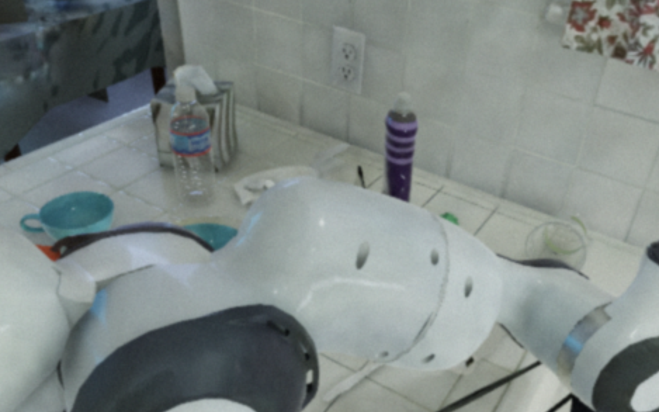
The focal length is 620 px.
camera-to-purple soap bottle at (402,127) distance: 894 millimetres.
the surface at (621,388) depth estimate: 493 millimetres.
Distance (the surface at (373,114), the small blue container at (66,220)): 550 millimetres.
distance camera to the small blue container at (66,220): 1008 millimetres.
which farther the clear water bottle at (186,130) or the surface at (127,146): The surface at (127,146).
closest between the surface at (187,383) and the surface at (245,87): The surface at (187,383).
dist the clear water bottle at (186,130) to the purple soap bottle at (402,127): 338 millimetres.
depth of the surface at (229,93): 1166 millimetres.
